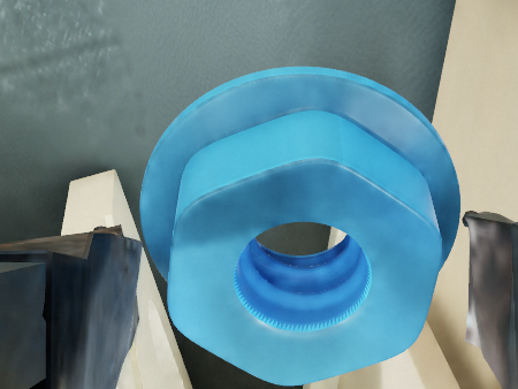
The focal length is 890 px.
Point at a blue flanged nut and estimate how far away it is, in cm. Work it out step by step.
Pixel: (396, 160)
Edges: (255, 72), (355, 370)
Apparent span = √((355 − 255)² + (370 − 72)²) = 314 px
Real span ≈ 3.2 cm
Distance = focal length × real span ÷ apparent span = 890 × 3.2 ÷ 314 = 9.1 cm
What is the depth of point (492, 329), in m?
0.090
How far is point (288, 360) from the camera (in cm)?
9.2
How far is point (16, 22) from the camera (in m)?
0.214
